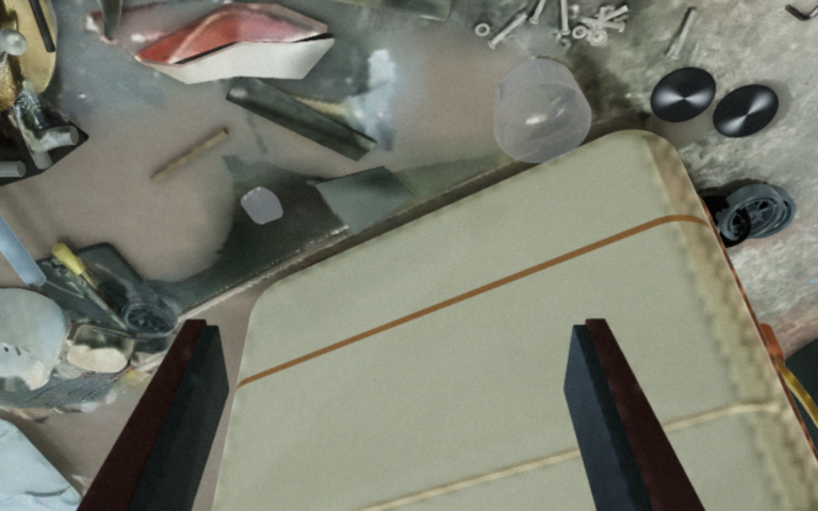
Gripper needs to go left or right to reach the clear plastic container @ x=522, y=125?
right
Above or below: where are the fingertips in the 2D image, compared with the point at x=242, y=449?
above
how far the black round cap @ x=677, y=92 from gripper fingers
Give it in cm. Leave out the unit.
42.0
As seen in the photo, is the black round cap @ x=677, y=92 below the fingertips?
no
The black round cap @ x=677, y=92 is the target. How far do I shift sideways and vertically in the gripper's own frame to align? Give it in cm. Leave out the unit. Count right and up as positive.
20.0, -6.2
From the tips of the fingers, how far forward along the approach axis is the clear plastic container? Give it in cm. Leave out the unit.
37.5
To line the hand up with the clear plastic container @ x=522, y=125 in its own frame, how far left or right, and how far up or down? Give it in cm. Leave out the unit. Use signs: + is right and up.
9.0, -9.1
